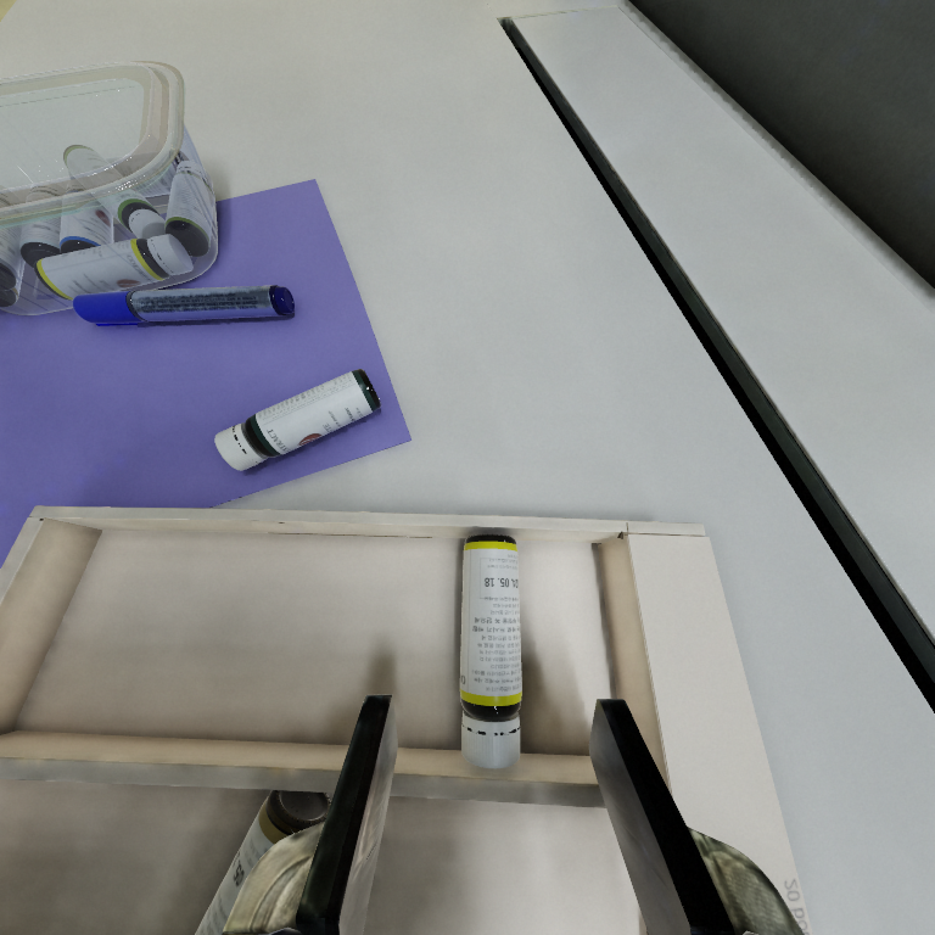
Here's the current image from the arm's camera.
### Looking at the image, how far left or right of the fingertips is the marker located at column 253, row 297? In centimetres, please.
Probably 13.7 cm to the left.

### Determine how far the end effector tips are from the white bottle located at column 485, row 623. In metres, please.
Roughly 0.031 m.

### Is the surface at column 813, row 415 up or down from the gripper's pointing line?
The gripper should go up.

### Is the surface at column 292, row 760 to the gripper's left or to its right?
Left, as far as I can tell.

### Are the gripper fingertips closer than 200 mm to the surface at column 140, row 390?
No

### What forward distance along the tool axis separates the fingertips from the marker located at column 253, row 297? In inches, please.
That'd be 6.1 in.

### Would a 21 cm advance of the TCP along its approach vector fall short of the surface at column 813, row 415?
No

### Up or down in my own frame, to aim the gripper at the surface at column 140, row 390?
Go up.

